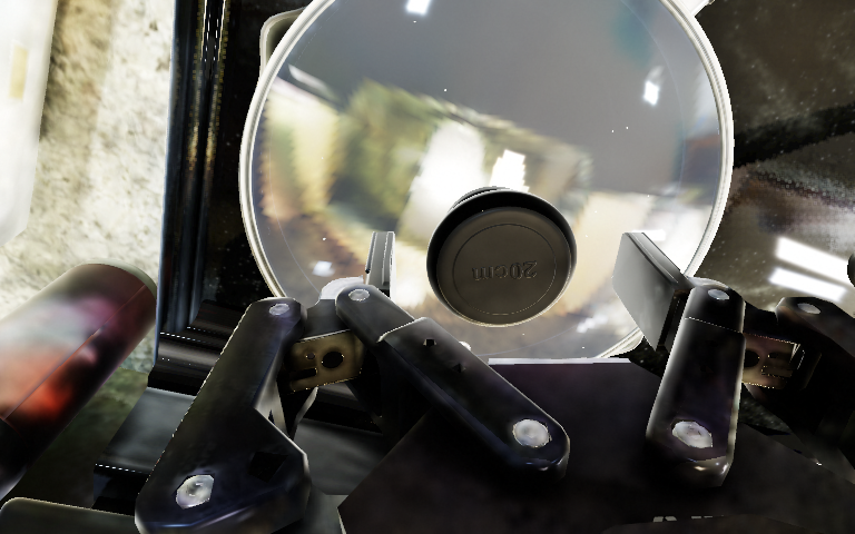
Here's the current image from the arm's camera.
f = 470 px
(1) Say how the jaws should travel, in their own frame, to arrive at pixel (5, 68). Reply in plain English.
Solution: Looks like 10.5 inches to the left, 1.7 inches up and 5.8 inches forward.
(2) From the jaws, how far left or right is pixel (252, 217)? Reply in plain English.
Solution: Close to 3.9 inches to the left.
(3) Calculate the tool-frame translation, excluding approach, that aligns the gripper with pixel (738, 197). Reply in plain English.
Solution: To center pixel (738, 197) on the tool axis, the gripper moves 7.2 inches to the right and 1.4 inches down.
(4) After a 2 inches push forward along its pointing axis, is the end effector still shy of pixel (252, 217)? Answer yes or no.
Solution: no
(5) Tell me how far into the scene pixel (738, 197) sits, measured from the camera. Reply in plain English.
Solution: Somewhere near 12.5 inches.
